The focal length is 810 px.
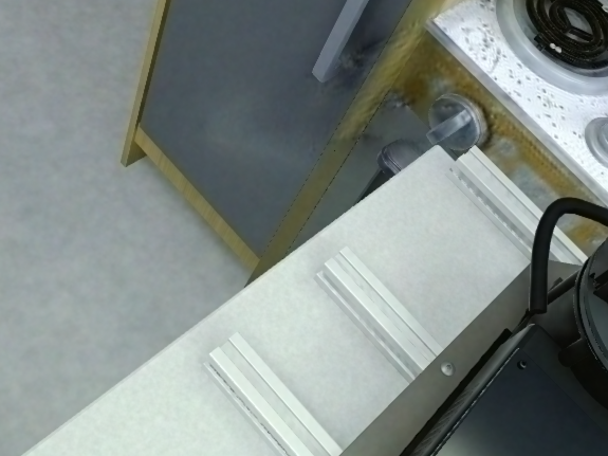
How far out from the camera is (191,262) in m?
1.183

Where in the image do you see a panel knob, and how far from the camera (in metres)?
(447, 120), 0.703 metres

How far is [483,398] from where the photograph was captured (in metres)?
0.377

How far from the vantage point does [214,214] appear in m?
1.121

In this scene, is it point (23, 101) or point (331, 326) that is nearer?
point (331, 326)

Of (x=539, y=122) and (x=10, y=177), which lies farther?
(x=10, y=177)

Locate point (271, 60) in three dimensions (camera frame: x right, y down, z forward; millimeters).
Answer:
(-35, -178, 859)

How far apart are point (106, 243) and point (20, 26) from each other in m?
0.407

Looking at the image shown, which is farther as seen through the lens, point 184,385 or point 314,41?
point 314,41

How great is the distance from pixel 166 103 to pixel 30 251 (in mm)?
282

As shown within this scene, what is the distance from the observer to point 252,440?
40.4 cm

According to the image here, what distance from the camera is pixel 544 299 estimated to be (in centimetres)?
41.7

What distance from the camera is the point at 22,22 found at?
4.262 ft

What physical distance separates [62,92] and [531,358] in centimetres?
102.2

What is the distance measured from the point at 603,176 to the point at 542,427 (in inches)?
13.03

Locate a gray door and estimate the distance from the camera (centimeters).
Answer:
(269,53), 85.5 centimeters

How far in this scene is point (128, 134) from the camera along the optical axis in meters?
1.166

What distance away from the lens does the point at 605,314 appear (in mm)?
381

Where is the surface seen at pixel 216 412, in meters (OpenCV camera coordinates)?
(-0.043, 0.091, 0.405)
